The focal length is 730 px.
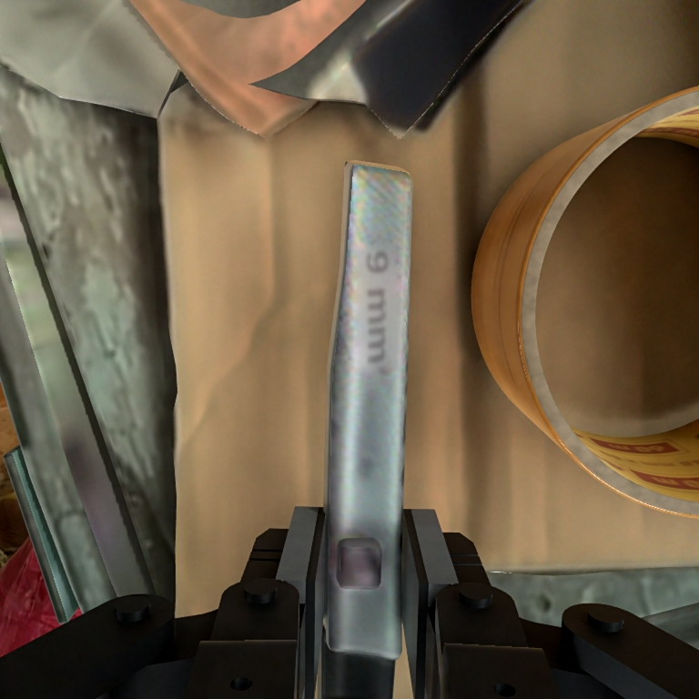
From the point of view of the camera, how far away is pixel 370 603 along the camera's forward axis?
5.85 inches

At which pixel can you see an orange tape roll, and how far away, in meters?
(508, 241), 0.145 meters

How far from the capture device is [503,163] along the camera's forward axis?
17.3 centimetres

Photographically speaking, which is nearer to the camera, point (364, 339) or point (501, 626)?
point (501, 626)

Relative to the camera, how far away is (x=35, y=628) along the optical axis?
754 mm

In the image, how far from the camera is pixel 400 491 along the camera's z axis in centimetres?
14.7

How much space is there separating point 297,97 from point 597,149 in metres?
0.071

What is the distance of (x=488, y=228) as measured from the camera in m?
0.169

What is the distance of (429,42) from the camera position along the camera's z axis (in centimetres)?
16.2

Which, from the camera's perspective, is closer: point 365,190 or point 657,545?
point 365,190

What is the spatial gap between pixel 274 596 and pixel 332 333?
0.053 m

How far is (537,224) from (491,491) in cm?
8.3

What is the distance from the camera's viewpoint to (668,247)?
17.7 centimetres

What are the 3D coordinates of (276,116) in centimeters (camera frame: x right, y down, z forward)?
(-1.7, -5.3, 16.8)

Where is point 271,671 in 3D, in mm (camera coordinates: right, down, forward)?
(-9, 37, 85)

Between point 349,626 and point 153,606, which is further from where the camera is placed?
point 349,626

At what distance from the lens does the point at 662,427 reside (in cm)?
18.5

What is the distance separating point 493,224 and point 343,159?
3.9 centimetres
